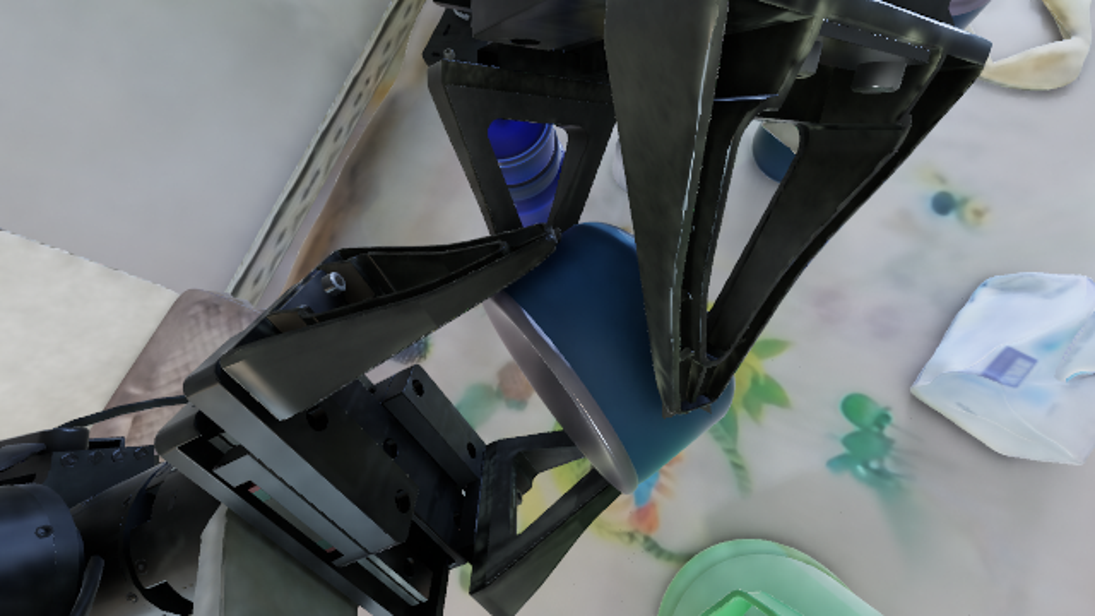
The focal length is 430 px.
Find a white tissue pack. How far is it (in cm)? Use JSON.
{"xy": [998, 337], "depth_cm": 33.6}
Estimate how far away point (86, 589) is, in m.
0.118
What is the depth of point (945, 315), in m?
0.387
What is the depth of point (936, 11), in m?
0.060
